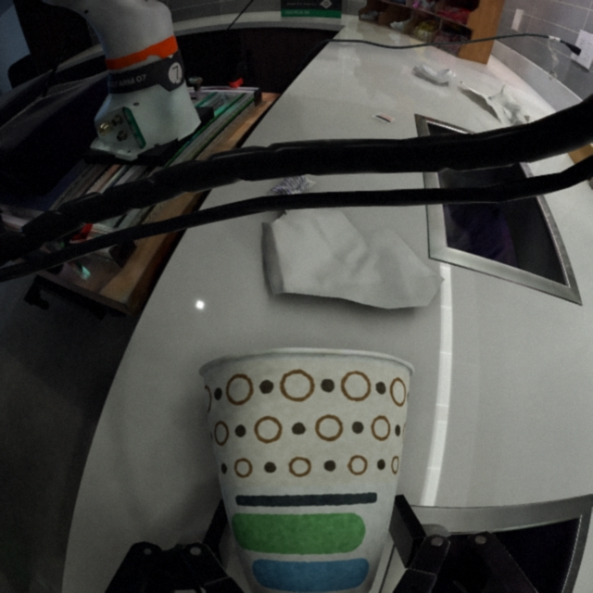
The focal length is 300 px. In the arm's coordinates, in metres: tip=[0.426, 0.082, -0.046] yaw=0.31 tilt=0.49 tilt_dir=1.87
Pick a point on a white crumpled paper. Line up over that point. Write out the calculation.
White crumpled paper: at (315, 239)
Where the gripper would land: (311, 501)
Gap right in the image ~ 0.006 m
Gap up in the image ~ 0.179 m
Image right, in the arm's axes = (cos(yaw), sin(yaw)) = (cos(0.31), sin(0.31)) = (0.952, 0.305)
Image up, in the arm's axes = (-sin(yaw), cos(yaw)) = (-0.305, 0.952)
Move = gap right * image right + gap up * image up = 0.006 * (0.952, 0.305) + 0.179 * (-0.305, 0.952) = (-0.049, 0.172) m
Target = tip + move = (0.426, 0.082) + (-0.049, 0.172) = (0.377, 0.254) m
Length of the move = sqrt((-0.049)**2 + 0.172**2) = 0.179 m
Lined up before moving (within 0.02 m)? 0.179 >= 0.02, so no
